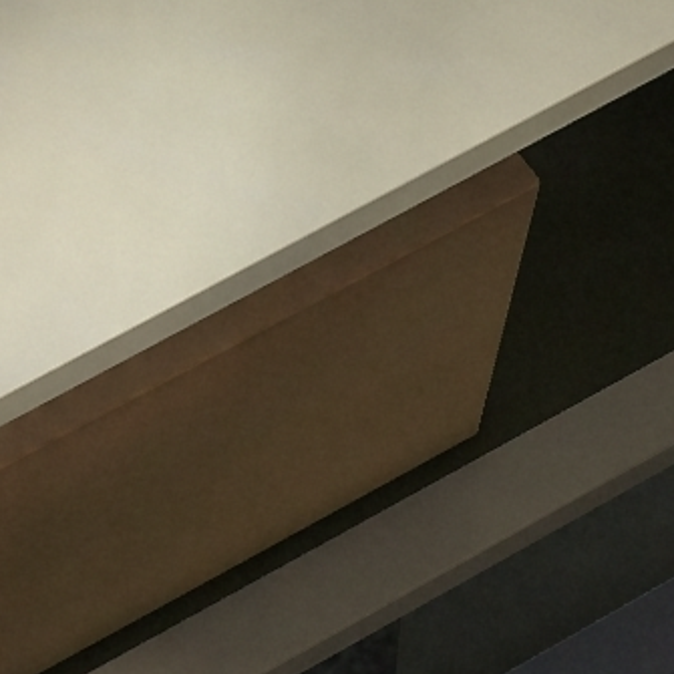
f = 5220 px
I want to know how far pixel (x=664, y=401) is from the camera. No need to be exact. Answer: 2.6 meters
How long would a straight line from pixel (x=77, y=453) to pixel (x=65, y=644) be? No need to be exact. Answer: 0.2 meters
Compute the depth of pixel (x=210, y=387) in camera coordinates. No need to be exact. Answer: 2.4 meters
I'd like the distance from the camera to pixel (x=55, y=493). No need to be exact. Answer: 2.4 meters
How far back from the lens is pixel (x=161, y=552)? No need to be exact. Answer: 2.5 meters
